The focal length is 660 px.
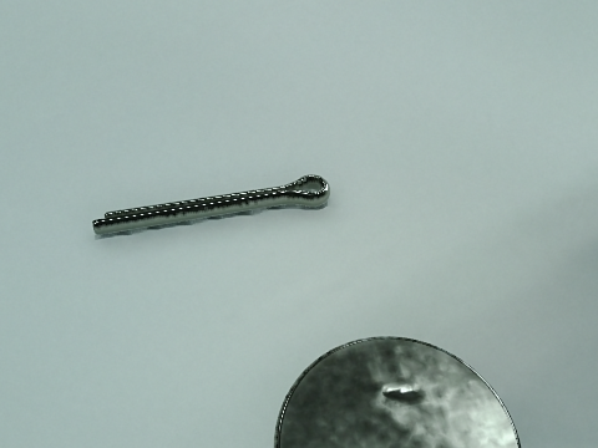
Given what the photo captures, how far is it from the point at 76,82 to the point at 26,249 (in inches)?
2.21

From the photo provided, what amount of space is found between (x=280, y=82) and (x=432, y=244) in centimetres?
6.6

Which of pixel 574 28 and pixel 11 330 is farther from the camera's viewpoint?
pixel 574 28

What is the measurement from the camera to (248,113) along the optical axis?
173mm

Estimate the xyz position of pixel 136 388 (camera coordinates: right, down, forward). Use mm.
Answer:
(-30, 30, 122)

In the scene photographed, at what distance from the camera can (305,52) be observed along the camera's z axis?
0.628 feet

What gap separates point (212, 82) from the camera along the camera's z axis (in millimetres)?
180

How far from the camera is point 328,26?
201 millimetres

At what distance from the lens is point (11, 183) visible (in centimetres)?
15.3

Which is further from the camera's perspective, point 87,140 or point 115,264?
point 87,140

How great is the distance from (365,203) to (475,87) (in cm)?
5.7

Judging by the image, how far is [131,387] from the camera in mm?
122

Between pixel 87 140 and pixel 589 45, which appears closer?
pixel 87 140

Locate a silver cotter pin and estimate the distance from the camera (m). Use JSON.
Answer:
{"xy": [160, 210], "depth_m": 0.144}

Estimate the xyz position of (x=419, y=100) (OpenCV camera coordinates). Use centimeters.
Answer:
(3.3, -3.4, 18.0)

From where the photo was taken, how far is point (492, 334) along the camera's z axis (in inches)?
5.23

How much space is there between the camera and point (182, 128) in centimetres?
16.8

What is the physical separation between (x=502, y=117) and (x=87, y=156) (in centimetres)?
10.8
